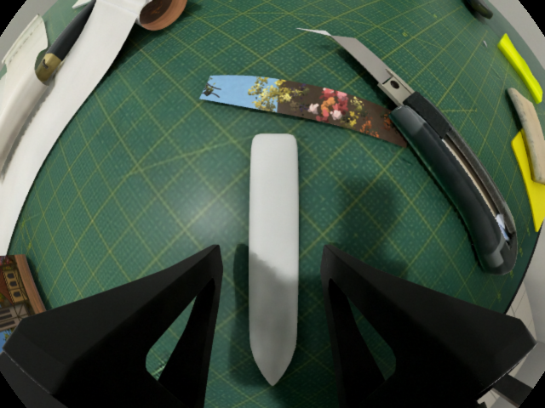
Q: How far off is the printed paper strip @ (340, 113) from whoever took this picture?
A: 11.1 centimeters.
Q: i need the depth for the flat yellow rectangle @ (516, 150)
A: 10.8 centimeters.
Q: camera to the grey black utility knife @ (489, 243) distance pls
A: 8.8 centimeters.
Q: What's the depth to the white bone folder @ (277, 158)?
A: 10.6 centimeters.
